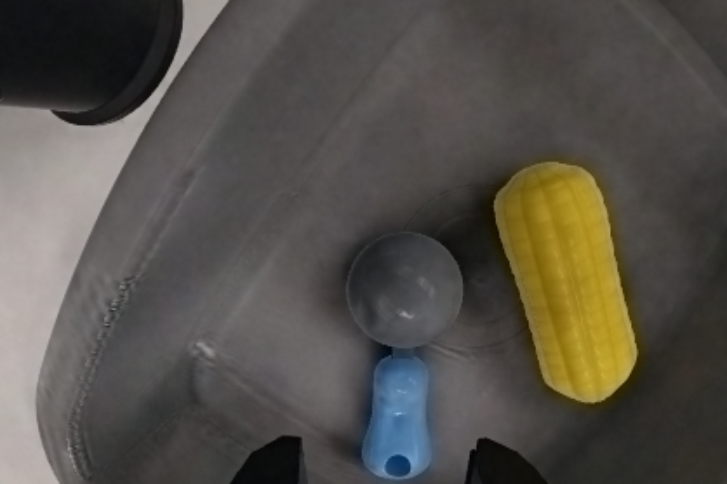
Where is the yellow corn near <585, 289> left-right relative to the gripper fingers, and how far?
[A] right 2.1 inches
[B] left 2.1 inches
A
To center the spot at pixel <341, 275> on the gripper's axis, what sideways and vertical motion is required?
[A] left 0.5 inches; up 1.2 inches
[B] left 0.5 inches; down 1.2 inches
A
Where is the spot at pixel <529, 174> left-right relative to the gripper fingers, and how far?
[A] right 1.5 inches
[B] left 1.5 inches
A
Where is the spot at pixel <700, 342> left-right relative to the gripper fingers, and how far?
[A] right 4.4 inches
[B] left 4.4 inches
A
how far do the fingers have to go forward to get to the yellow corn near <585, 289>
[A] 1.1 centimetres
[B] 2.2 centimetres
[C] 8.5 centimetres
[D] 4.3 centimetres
B
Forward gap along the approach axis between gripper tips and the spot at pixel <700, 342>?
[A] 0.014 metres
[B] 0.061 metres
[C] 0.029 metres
C
